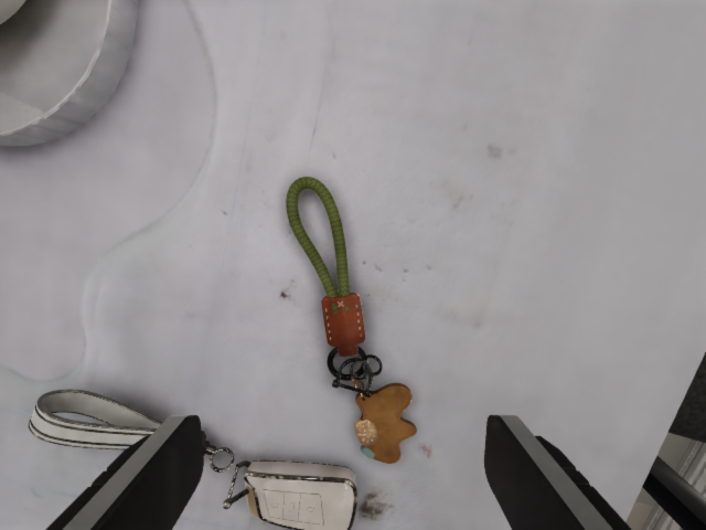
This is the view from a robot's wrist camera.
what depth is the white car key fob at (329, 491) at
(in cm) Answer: ~17.6 cm.
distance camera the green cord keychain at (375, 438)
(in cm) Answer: ~18.2 cm.
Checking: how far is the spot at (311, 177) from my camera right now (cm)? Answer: ~15.9 cm.
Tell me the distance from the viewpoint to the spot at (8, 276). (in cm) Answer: ~17.1 cm.
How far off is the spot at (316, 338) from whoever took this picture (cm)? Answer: ~17.7 cm.
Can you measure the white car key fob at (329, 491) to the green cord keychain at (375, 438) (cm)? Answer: ~4.1 cm.
